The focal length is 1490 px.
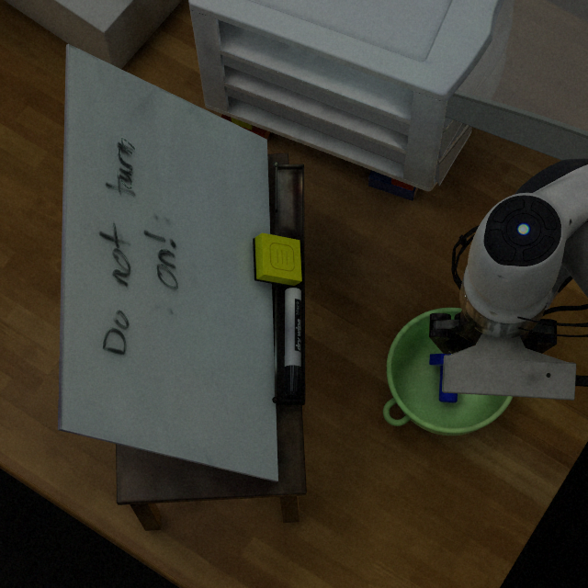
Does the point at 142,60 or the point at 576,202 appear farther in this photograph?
the point at 142,60

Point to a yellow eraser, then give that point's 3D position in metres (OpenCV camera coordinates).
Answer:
[281,253], at (-0.014, -0.045, 1.628)

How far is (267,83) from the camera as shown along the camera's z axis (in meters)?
1.797

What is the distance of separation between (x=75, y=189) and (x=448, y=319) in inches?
16.98

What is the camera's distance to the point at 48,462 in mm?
1791

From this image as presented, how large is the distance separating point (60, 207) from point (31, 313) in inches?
5.80

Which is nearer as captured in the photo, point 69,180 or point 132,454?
point 69,180

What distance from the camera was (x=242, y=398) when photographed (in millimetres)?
1554

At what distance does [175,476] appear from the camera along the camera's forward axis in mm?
1581

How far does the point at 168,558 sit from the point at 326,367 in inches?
11.75

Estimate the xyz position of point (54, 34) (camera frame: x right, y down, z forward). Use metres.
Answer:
(-0.320, -0.347, 1.991)

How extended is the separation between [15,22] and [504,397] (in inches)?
32.49

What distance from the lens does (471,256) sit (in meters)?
1.412

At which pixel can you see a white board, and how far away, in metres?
(160, 340), 1.483 metres

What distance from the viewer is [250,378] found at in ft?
5.160

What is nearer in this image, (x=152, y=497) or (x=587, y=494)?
(x=152, y=497)

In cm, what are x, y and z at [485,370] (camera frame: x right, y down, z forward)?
(19.3, 7.7, 149.6)

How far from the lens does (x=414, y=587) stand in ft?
5.674

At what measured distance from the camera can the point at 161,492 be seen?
62.00 inches
